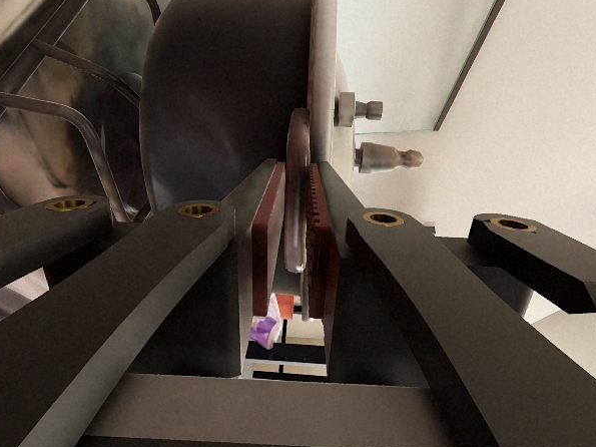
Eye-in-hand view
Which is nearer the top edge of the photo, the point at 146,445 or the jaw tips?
the jaw tips

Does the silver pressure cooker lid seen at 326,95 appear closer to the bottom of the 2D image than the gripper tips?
no

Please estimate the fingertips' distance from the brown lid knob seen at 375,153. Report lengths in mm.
133

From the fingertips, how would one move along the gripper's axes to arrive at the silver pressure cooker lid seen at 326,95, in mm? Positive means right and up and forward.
(12, 35, 17)

